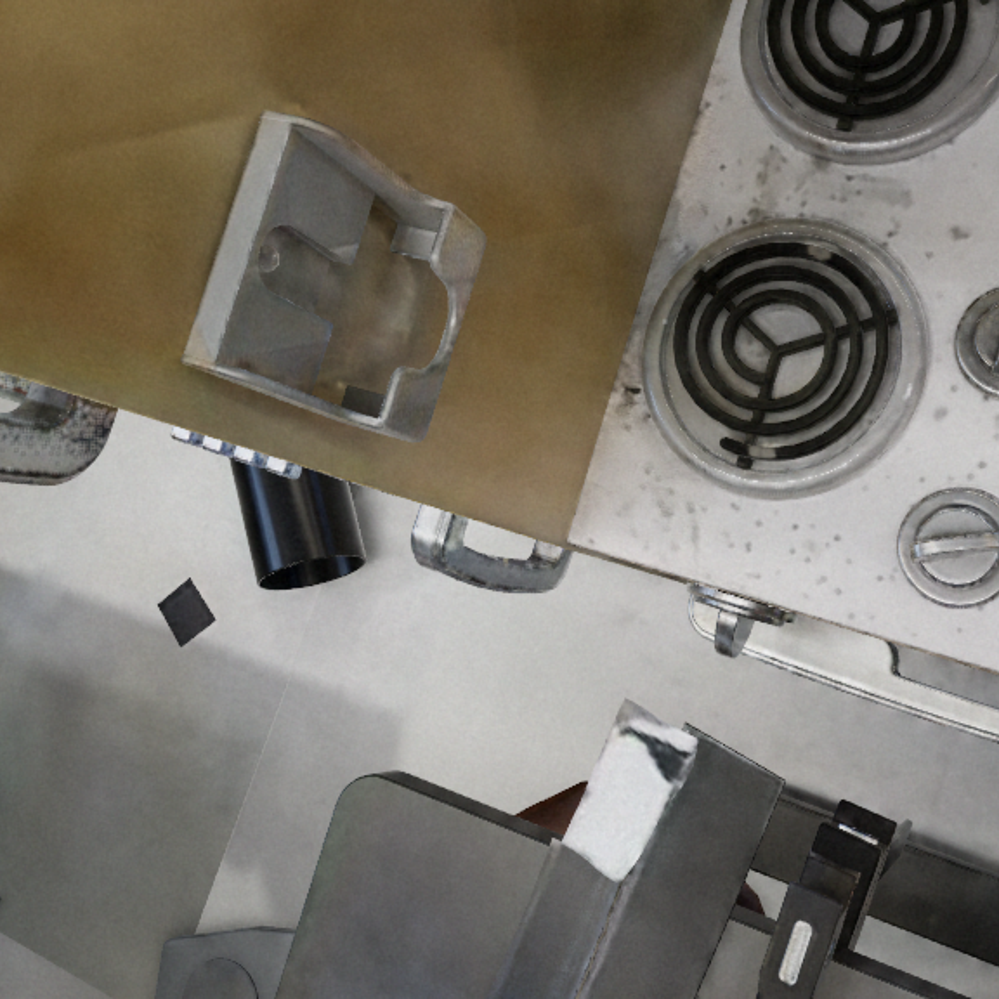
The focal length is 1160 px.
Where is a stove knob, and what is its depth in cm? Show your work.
Position in the image: (940, 545)
Edge pixels: (922, 522), (991, 573)
Span in the image = sqrt((991 - 922)^2 + (573 - 522)^2) = 86 px
True span: about 3.6 cm
Depth = focal length * true span / span in the image = 1160 * 3.6 / 86 = 48.6 cm
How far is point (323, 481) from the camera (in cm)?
116.4
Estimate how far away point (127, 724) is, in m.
1.281
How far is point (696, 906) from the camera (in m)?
0.377
